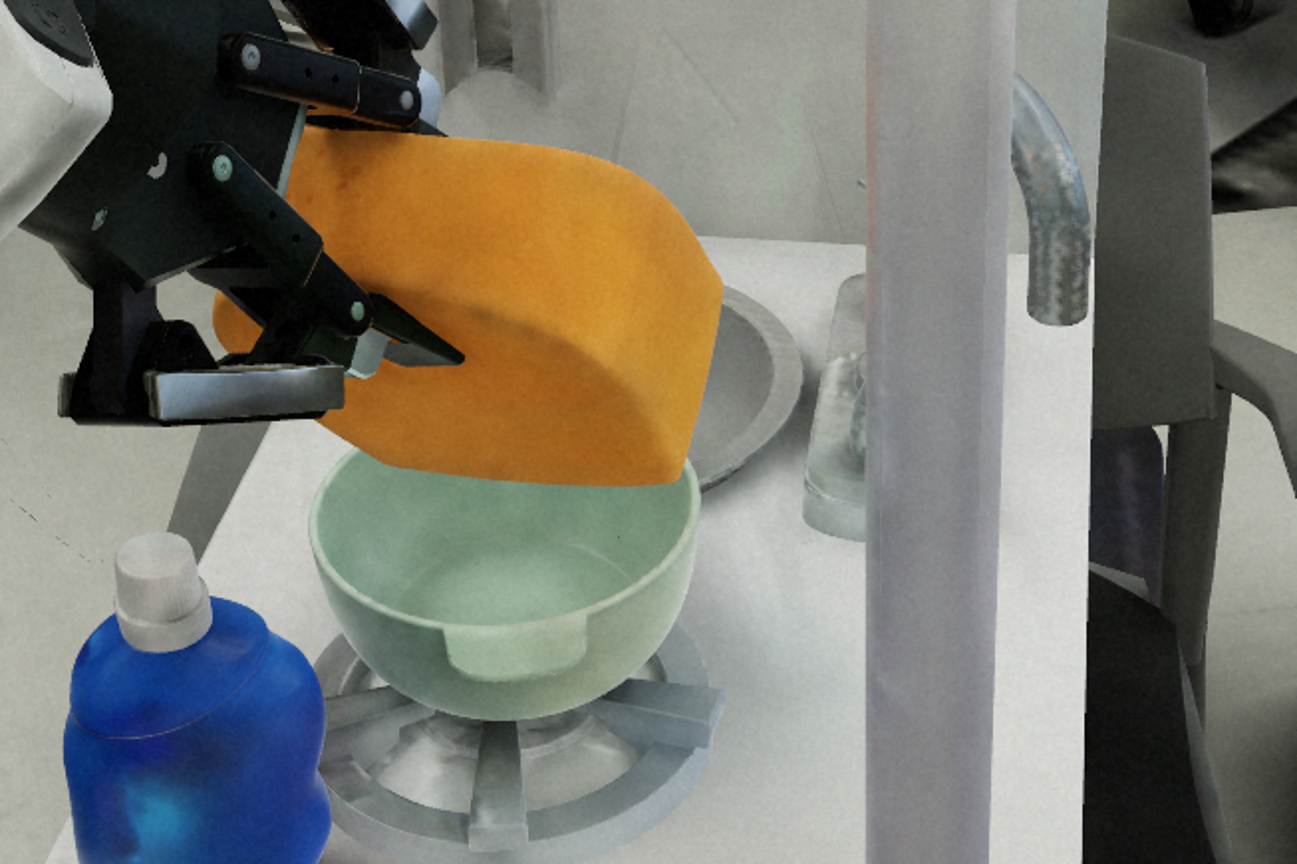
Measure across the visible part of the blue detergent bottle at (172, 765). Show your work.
Real size: about 7.0 cm
Edge pixels: (65, 772), (319, 757)
Size in the image = sqrt((319 - 65)^2 + (772 - 757)^2) = 254 px
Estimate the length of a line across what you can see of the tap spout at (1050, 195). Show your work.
Real size: about 7.5 cm
Edge pixels: (1040, 95), (1065, 325)
Size in the image = sqrt((1065 - 1040)^2 + (325 - 95)^2) = 231 px
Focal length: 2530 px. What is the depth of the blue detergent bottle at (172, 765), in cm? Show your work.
Distance from the camera = focal length * real size / size in the image = 2530 * 7.0 / 254 = 69.7 cm
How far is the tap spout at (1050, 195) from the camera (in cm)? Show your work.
Distance from the camera = focal length * real size / size in the image = 2530 * 7.5 / 231 = 82.1 cm
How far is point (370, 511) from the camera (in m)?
0.805
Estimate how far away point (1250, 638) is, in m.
2.122
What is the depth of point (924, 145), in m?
0.428
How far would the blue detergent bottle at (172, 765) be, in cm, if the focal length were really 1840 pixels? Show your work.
Distance from the camera = focal length * real size / size in the image = 1840 * 7.0 / 254 = 50.7 cm
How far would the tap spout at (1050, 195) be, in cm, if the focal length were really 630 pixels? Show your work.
Distance from the camera = focal length * real size / size in the image = 630 * 7.5 / 231 = 20.5 cm
